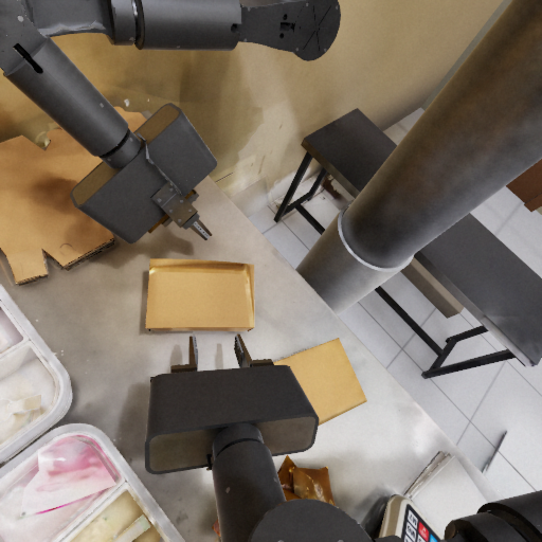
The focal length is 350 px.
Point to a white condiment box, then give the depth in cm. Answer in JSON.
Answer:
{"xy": [26, 438], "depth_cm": 33.6}

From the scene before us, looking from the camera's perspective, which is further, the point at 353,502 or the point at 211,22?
the point at 353,502

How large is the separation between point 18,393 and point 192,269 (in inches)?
9.26

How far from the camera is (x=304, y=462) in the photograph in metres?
0.464

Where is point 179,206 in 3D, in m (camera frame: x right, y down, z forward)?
(-0.103, -0.072, 0.388)

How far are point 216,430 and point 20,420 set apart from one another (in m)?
0.240

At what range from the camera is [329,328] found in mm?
559

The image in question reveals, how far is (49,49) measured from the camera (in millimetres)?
270

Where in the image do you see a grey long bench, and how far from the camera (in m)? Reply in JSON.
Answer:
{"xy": [485, 286], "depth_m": 1.159}

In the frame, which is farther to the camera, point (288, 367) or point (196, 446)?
point (288, 367)

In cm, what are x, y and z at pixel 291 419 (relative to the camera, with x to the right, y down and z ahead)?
(1.8, 12.9, 30.0)

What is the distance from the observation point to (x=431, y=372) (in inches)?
58.83

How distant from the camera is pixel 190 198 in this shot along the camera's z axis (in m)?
0.414

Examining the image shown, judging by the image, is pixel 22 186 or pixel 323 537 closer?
pixel 323 537

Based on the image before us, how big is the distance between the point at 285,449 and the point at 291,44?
0.454 m

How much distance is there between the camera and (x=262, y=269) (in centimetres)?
57.2

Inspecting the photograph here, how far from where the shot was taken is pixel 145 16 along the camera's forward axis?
0.315 metres

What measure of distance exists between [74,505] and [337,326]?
0.401 m

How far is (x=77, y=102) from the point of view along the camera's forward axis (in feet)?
0.965
